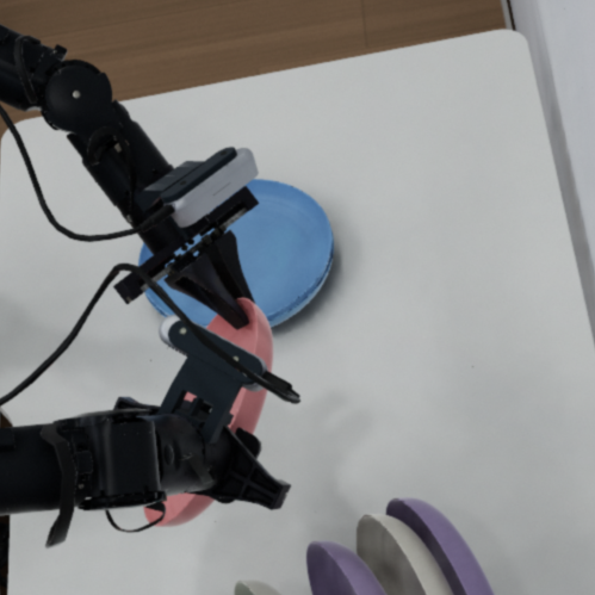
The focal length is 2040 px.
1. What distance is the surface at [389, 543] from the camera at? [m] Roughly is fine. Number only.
1.7
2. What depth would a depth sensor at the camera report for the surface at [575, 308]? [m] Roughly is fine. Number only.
2.0
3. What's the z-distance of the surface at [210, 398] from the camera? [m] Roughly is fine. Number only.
1.4
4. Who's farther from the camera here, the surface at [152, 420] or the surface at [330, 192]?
surface at [330, 192]
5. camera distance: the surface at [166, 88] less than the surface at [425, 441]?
no
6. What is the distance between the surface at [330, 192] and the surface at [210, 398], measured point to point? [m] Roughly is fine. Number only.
0.7
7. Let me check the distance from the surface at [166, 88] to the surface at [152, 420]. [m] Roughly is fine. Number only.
2.1
